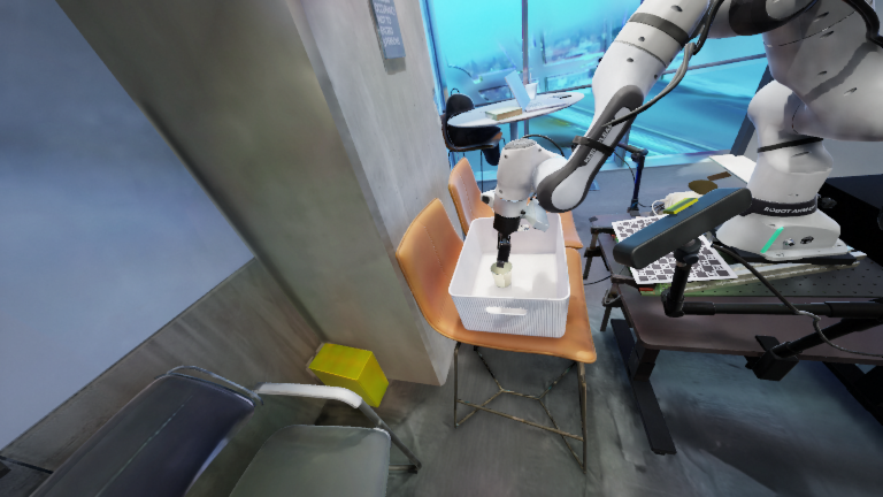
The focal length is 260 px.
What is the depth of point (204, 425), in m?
0.723
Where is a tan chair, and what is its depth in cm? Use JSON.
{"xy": [427, 261], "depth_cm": 79.9}
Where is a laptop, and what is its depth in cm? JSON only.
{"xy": [524, 97], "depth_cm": 157.6}
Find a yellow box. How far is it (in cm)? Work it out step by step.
Location: (346, 362)
Opposite edges: (317, 354), (387, 385)
Apparent size = sqrt((387 - 317)^2 + (385 - 354)^2) = 77 px
Real size: about 40.5 cm
Depth = focal length * real size / apparent size = 260 * 40.5 / 77 = 136.8 cm
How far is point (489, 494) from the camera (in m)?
0.997
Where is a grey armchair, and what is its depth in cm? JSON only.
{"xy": [199, 423], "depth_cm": 71.7}
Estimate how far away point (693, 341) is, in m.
0.595
